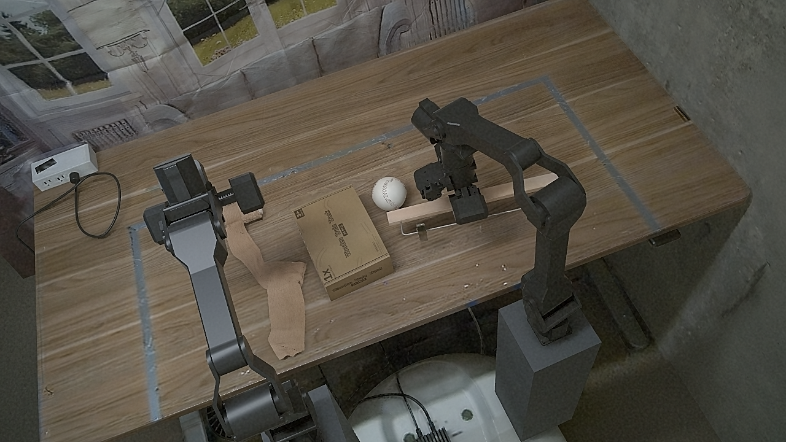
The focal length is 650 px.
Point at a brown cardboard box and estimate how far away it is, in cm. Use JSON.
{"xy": [329, 215], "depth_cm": 134.1}
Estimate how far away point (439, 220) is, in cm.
138.5
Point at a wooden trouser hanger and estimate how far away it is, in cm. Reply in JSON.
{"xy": [406, 212], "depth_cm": 130.5}
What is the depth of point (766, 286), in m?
1.416
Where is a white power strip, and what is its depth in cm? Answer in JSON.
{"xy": [88, 164], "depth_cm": 154.5}
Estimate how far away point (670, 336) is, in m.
1.960
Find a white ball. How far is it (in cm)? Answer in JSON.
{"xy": [391, 198], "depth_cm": 135.9}
